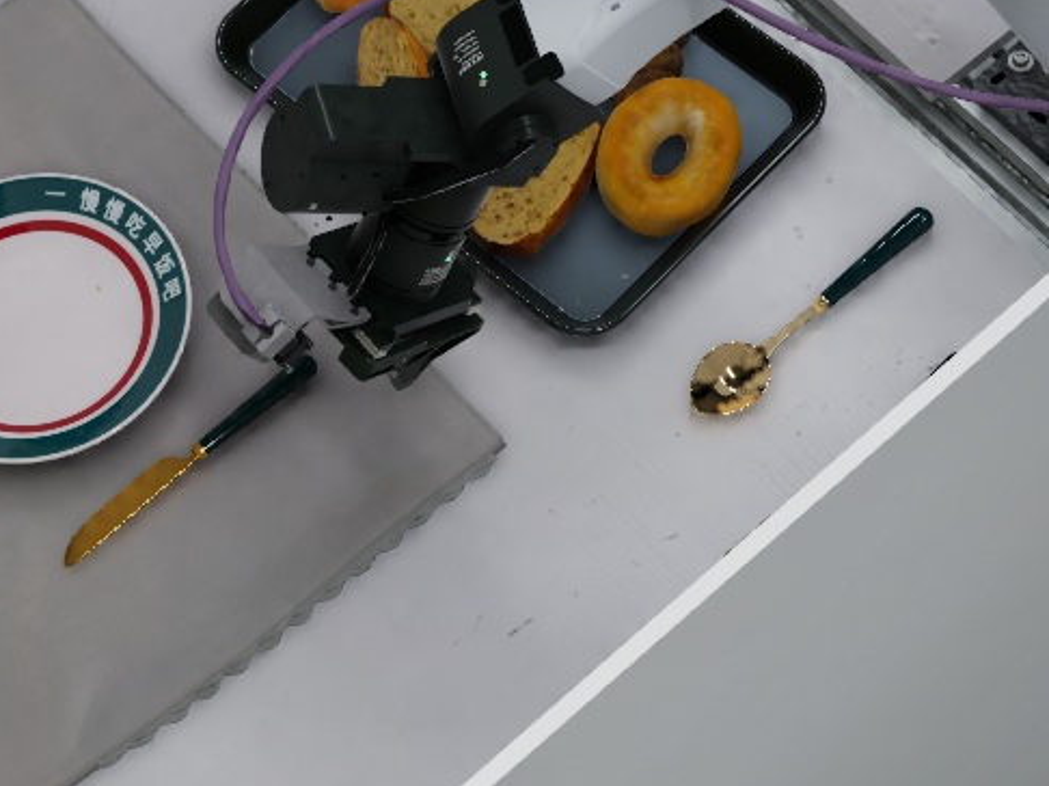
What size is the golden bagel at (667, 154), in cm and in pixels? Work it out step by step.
Actual span: about 10.1 cm
Edges: (631, 228), (703, 84)
Span in the image = sqrt((703 - 631)^2 + (228 - 84)^2) = 161 px
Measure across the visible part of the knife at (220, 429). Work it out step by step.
Actual span: about 19.1 cm
Edges: (64, 553), (312, 357)
Span in the image = sqrt((312 - 64)^2 + (553 - 357)^2) = 316 px
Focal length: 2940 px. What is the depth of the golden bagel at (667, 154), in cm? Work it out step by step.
Distance from the camera = focal length * actual span / span in the image = 2940 * 10.1 / 161 = 184.4 cm
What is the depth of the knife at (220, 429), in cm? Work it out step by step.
Distance from the camera = focal length * actual span / span in the image = 2940 * 19.1 / 316 = 177.7 cm
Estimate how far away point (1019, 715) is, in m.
1.15
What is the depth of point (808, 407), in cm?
176.7
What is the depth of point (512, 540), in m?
1.75
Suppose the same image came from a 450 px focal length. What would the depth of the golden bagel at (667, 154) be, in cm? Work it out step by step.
Distance from the camera = focal length * actual span / span in the image = 450 * 10.1 / 161 = 28.2 cm
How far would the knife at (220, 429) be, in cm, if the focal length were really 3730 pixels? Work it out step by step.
Distance from the camera = focal length * actual span / span in the image = 3730 * 19.1 / 316 = 225.5 cm
